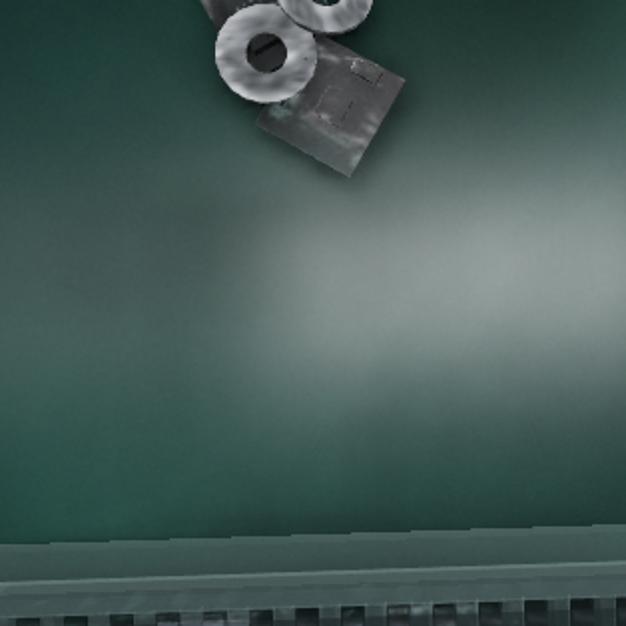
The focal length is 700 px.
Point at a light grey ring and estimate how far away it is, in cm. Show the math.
Pixel: (254, 24)
Edges: (226, 22), (303, 88)
Size in pixels = √((303 − 226)² + (88 − 22)²) = 101 px
True size ≈ 3.4 cm
Distance = focal length × true size / size in pixels = 700 × 3.4 / 101 = 23.6 cm
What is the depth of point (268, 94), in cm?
23.4
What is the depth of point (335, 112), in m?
0.236
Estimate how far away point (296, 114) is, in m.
0.238
